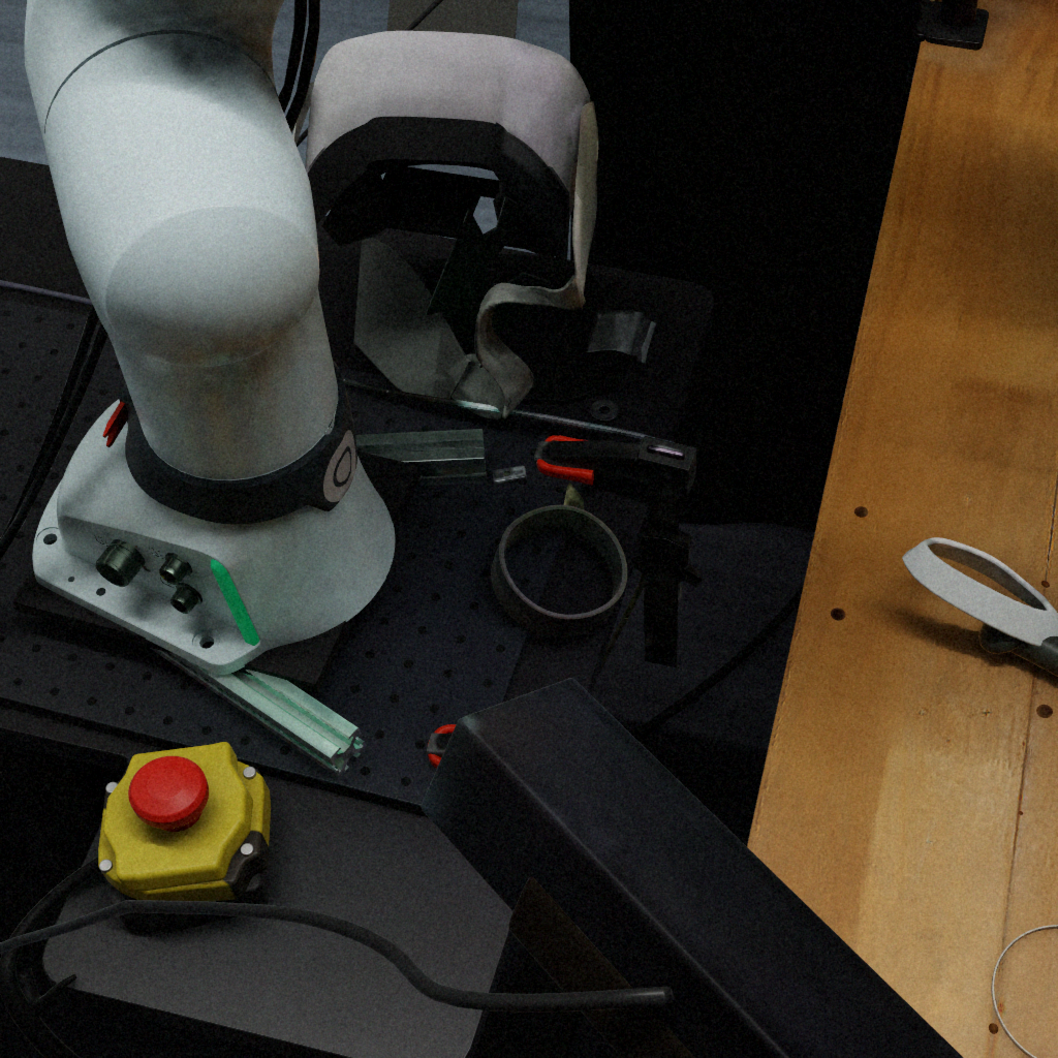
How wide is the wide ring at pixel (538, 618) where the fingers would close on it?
8.6 centimeters.
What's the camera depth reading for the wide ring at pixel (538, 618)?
105.2 centimeters.
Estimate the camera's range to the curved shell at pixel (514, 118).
105.8 centimeters.
